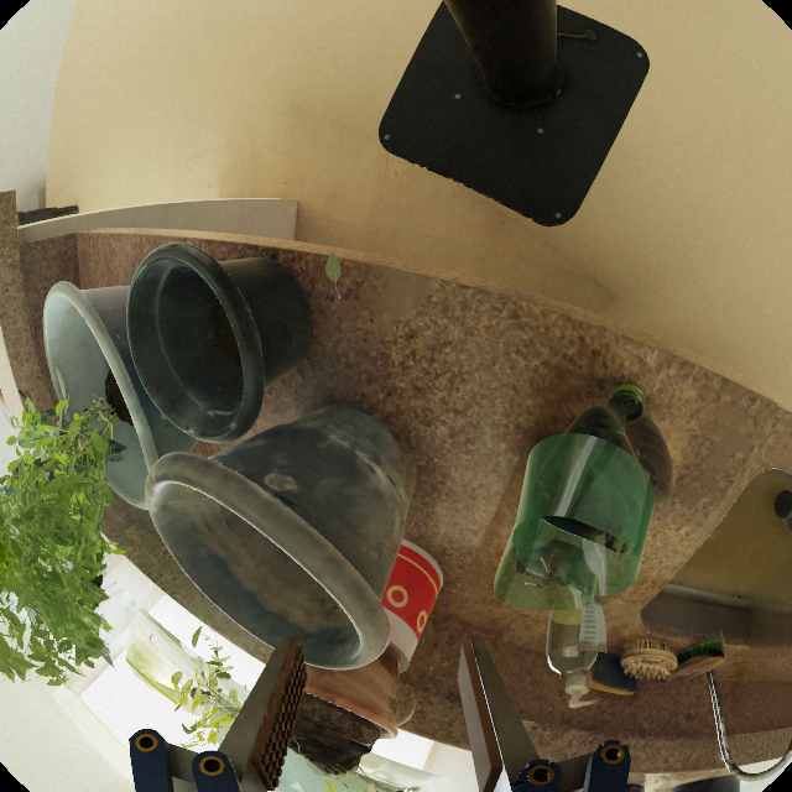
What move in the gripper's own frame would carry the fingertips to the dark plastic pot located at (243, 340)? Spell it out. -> One hundred fifteen millimetres left, one hundred twenty-five millimetres up, one hundred seventy millimetres forward.
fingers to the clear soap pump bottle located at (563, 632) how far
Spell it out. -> Four hundred five millimetres.
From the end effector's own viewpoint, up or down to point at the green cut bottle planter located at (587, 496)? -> Up.
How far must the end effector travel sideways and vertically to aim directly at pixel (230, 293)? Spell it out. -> One hundred twenty-four millimetres left, one hundred sixty-two millimetres up.
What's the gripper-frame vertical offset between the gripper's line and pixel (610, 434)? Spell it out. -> Fifty-nine millimetres up.
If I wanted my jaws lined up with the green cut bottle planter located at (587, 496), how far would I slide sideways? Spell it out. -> One hundred fifteen millimetres right.
